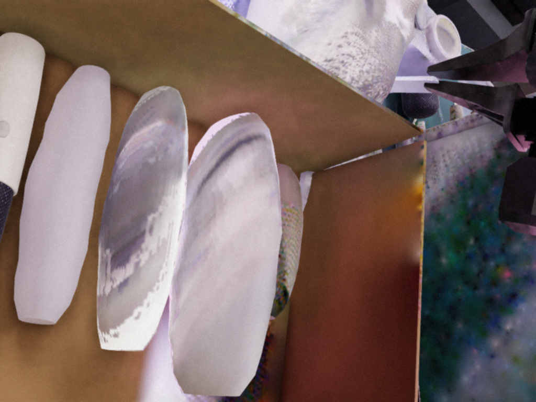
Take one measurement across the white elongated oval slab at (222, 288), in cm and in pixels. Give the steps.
Actual span ≈ 15.0 cm
Edge pixels: (206, 395), (249, 112)
Span in pixels = √((249 − 206)² + (395 − 112)²) = 286 px
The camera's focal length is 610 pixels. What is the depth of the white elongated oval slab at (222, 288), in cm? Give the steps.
Distance = focal length × actual span ÷ span in pixels = 610 × 15.0 ÷ 286 = 32.0 cm
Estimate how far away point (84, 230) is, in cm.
29.7
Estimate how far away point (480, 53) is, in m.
0.404
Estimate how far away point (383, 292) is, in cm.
35.9
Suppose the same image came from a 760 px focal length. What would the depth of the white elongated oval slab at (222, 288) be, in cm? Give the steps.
Distance = focal length × actual span ÷ span in pixels = 760 × 15.0 ÷ 286 = 39.9 cm
